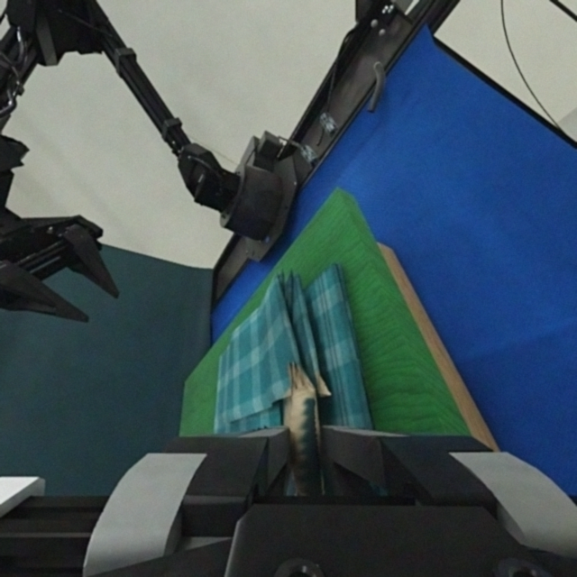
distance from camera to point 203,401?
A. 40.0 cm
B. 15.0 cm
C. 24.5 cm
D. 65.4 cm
A. 40.0 cm
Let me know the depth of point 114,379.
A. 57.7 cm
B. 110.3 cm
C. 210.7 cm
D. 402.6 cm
A. 57.7 cm
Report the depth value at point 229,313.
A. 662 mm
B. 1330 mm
A. 662 mm
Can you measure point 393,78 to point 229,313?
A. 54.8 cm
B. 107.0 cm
A. 54.8 cm
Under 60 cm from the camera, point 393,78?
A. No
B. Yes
B. Yes
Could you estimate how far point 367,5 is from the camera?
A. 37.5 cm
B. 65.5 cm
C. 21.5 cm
A. 37.5 cm
